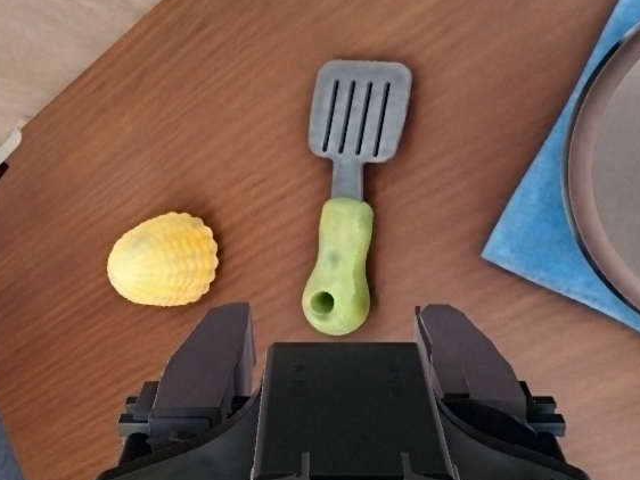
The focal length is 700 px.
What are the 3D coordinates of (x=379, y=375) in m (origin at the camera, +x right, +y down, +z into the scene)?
(0.010, 0.023, 0.117)

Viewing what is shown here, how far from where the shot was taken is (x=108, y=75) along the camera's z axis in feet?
0.96

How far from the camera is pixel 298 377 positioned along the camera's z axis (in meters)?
0.12

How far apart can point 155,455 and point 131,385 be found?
173 millimetres

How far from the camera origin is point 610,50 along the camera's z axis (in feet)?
0.64

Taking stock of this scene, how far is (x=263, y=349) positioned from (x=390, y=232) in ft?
0.23

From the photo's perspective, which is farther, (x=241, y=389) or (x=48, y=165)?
(x=48, y=165)

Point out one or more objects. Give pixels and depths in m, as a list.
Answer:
- green handled spatula (344, 216): 0.231 m

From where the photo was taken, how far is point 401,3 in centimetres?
23.1

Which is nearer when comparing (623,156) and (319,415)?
(319,415)

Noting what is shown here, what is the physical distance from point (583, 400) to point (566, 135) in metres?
0.08

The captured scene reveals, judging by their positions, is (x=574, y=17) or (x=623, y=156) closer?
(x=623, y=156)

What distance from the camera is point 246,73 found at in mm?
261

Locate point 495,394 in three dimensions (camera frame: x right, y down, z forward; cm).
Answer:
(3.8, 3.3, 15.1)

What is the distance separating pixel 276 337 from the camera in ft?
0.87

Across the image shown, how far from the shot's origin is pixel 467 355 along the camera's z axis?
16.7 centimetres

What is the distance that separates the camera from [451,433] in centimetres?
13.4

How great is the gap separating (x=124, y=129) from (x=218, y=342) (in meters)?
0.15
